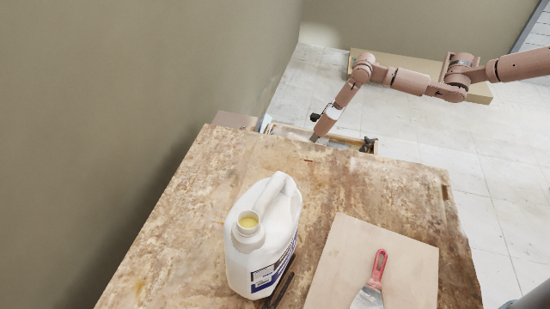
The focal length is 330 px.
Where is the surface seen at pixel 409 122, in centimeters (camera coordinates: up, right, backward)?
(27.7, 115.6, -281.1)

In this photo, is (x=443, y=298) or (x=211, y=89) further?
(x=211, y=89)

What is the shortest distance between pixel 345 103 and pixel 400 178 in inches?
12.10

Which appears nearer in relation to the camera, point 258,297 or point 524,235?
point 258,297

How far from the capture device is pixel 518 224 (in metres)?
2.095

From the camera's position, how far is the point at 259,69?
2.234 m

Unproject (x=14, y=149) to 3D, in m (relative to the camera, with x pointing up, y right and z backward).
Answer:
(0.008, -0.453, -0.569)

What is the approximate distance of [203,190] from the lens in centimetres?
99.2

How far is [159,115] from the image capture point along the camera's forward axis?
1033mm

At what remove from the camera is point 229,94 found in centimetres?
169.8

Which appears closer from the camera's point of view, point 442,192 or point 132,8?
point 132,8

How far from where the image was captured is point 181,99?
1.163 metres

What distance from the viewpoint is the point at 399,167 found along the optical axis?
1120 mm

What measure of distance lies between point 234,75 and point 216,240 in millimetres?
1046

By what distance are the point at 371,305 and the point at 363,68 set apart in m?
0.642

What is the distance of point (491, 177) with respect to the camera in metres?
2.391

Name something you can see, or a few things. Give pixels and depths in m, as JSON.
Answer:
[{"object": "red handled scraper", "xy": [374, 287], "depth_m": 0.791}, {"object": "white jug", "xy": [256, 215], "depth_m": 0.605}, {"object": "pale plywood board", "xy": [407, 259], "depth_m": 0.861}]

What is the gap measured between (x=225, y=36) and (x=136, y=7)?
0.678 m
